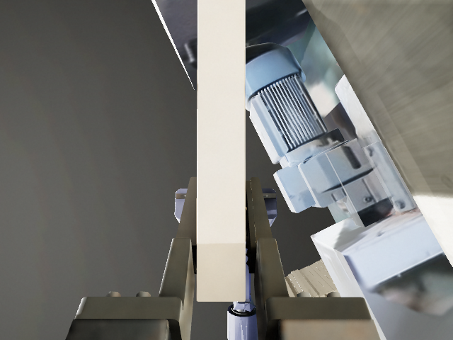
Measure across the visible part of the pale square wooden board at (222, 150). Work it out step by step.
Actual span ≈ 1.6 cm
Opposite edges: (196, 150), (245, 150)
Apparent span = 245 - 196 = 49 px
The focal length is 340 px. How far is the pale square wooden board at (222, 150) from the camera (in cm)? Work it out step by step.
Distance from the camera = focal length * actual span / apparent span = 340 * 1.6 / 49 = 11.1 cm
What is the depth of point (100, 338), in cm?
7.9
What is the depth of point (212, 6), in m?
0.11
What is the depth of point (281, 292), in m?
0.10
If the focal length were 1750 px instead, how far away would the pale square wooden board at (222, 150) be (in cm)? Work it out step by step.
Distance from the camera = focal length * actual span / apparent span = 1750 * 1.6 / 49 = 57.1 cm
